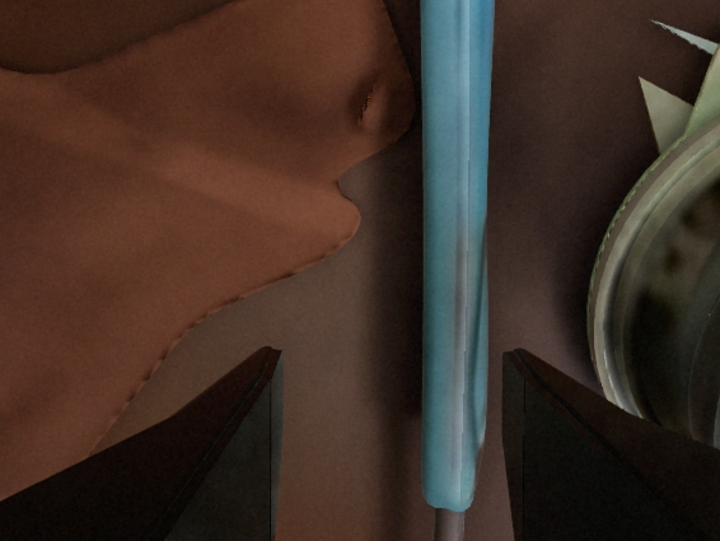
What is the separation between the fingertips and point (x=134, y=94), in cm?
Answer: ~6.7 centimetres.
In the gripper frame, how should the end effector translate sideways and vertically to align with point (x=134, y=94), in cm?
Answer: 3.9 centimetres left / 4.8 centimetres up.
